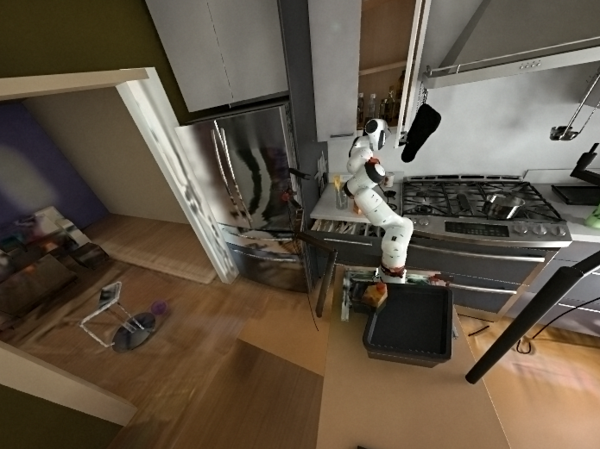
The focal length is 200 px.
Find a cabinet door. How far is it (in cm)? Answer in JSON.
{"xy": [333, 70], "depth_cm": 134.2}
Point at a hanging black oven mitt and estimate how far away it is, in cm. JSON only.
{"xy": [427, 124], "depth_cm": 126.4}
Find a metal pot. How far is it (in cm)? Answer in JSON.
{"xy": [506, 207], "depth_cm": 115.6}
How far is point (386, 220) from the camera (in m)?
0.964
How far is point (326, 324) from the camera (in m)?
1.875
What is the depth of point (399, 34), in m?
1.331
